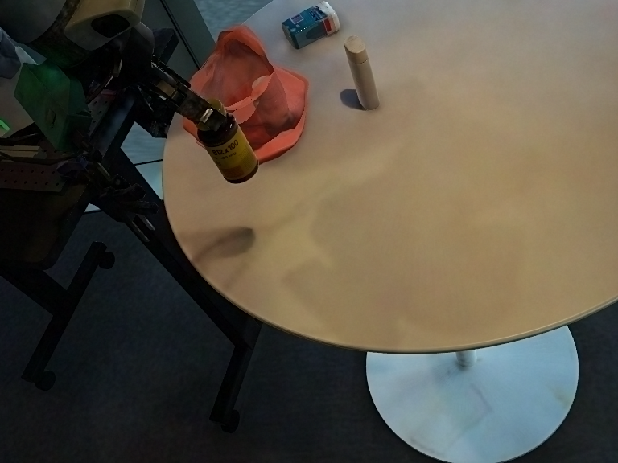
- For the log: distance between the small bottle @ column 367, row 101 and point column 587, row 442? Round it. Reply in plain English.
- That's roughly 1.15 metres.
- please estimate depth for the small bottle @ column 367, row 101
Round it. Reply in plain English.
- About 1.01 metres from the camera.
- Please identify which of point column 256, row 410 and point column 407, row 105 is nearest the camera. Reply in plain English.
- Point column 407, row 105 is closest.
